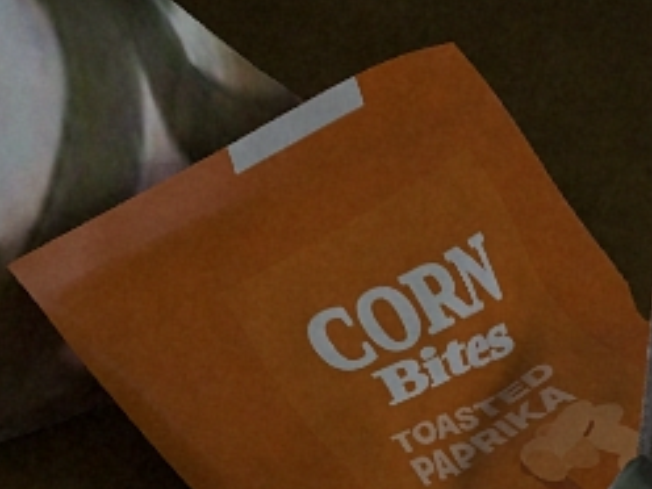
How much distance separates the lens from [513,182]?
1298mm

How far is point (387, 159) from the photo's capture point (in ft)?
4.20

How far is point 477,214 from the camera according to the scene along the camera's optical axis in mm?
1285

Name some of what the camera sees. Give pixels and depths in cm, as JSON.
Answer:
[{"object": "orange packet", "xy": [395, 211], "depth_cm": 127.3}]

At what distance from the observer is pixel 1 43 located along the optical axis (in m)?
1.23

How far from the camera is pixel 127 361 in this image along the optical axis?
122.6 cm

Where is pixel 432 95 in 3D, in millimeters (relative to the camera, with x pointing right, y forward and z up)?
(22, 1298, 30)

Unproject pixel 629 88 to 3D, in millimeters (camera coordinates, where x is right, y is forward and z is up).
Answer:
(65, 1370, 34)

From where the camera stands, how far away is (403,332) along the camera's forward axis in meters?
1.26

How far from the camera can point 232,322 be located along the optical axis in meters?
1.24

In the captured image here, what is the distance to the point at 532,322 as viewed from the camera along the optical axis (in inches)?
50.55
